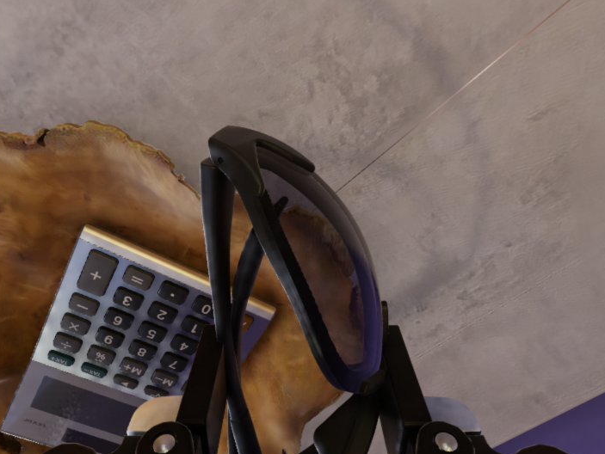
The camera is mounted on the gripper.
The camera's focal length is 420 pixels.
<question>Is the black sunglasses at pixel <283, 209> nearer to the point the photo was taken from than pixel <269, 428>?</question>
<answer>yes</answer>
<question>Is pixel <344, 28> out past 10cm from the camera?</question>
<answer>yes</answer>
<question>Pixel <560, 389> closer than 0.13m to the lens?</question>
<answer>no</answer>
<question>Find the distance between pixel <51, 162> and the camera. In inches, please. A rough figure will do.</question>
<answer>6in</answer>
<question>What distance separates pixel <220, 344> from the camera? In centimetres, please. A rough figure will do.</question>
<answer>12cm</answer>
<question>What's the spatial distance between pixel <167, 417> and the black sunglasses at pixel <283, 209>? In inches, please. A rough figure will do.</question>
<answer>2in</answer>
